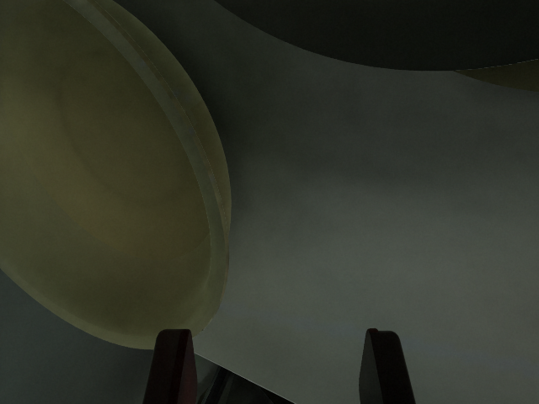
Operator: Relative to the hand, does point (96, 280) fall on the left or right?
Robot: left
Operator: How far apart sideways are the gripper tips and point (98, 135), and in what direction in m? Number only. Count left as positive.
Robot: 0.074
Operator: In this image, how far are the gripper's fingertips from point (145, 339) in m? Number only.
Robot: 0.102
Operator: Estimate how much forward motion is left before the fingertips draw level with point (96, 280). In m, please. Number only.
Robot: 0.096
